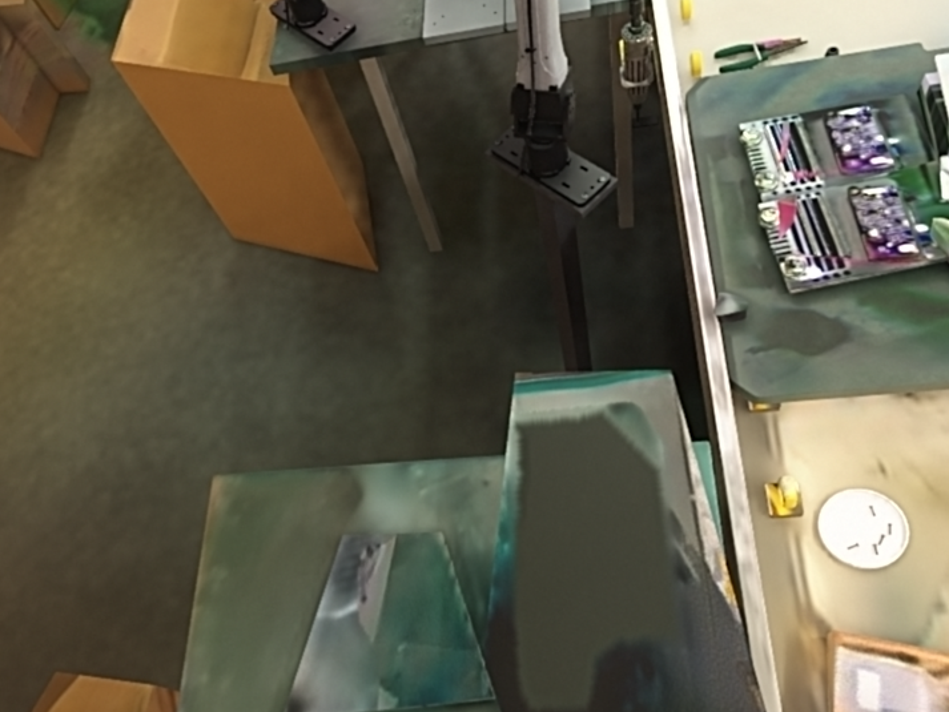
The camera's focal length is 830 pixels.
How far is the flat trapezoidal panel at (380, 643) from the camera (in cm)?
103.3
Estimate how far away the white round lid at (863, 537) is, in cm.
107.8
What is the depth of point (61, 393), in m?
2.319
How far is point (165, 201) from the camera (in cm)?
256.4
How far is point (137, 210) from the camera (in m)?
2.574
